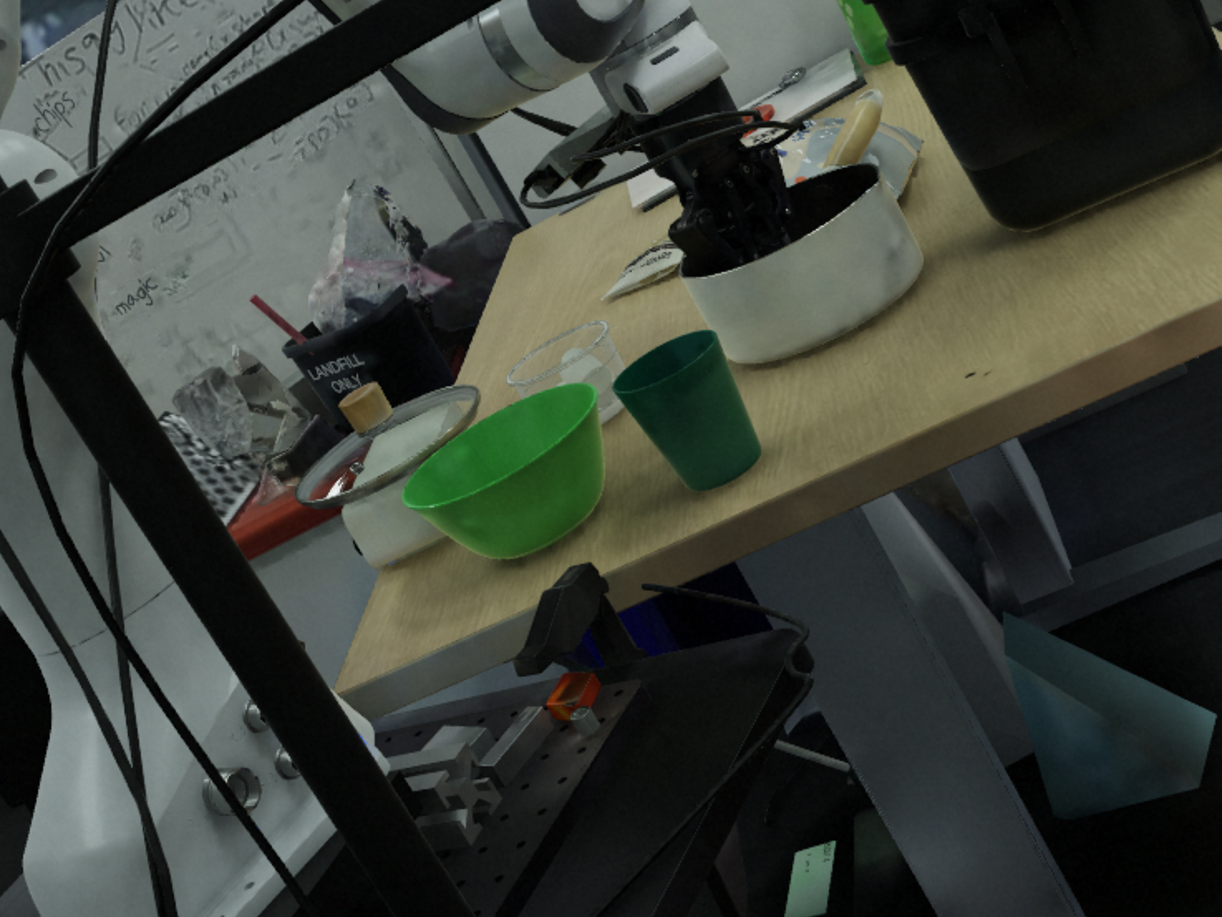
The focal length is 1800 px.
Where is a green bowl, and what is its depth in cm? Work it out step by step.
Position in the image: (499, 501)
Opposite edges: (432, 523), (601, 439)
Size in pixels = √((601 − 432)² + (523 − 439)²) = 189 px
Real size ≈ 12.9 cm
Distance from the camera = focal length × real size ÷ size in pixels = 1800 × 12.9 ÷ 189 = 122.9 cm
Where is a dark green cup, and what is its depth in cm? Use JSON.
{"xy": [659, 387], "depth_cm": 112.7}
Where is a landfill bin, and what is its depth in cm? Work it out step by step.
Position in the image: (387, 345)
Opposite edges: (296, 364), (419, 270)
Size in pixels = √((419 − 296)² + (364 − 270)²) = 155 px
Real size ≈ 21.6 cm
Distance from the camera = focal length × real size ÷ size in pixels = 1800 × 21.6 ÷ 155 = 250.8 cm
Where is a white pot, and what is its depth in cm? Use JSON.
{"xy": [853, 277], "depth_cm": 126.4}
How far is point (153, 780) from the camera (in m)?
0.87
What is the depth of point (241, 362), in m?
2.60
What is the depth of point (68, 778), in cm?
89.1
